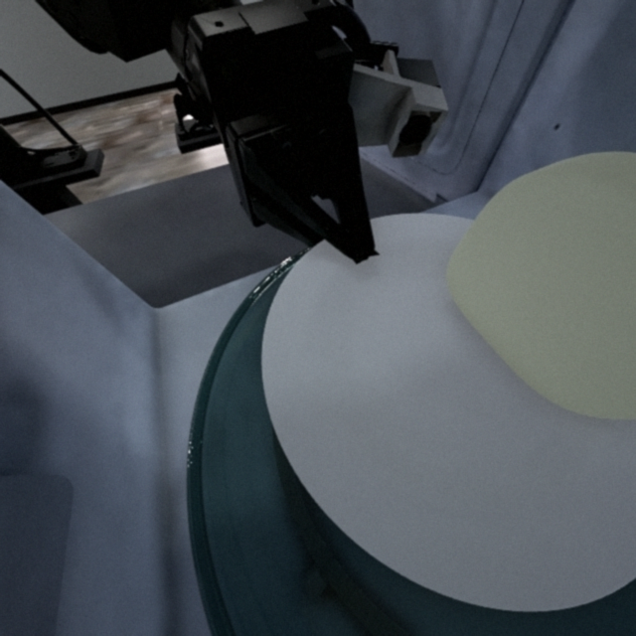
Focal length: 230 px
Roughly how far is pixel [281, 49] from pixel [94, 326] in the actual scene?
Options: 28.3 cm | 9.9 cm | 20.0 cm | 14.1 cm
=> 14.1 cm
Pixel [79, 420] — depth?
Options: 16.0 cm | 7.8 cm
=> 7.8 cm
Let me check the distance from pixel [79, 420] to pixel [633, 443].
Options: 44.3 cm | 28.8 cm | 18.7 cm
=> 18.7 cm
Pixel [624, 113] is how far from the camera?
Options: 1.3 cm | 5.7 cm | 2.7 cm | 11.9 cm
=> 11.9 cm
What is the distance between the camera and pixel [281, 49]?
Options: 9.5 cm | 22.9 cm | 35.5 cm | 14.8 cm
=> 9.5 cm
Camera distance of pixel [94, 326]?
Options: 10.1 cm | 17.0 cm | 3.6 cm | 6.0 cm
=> 10.1 cm
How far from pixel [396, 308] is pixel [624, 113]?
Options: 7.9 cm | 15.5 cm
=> 15.5 cm
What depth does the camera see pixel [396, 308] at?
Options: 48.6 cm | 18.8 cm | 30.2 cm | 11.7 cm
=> 11.7 cm
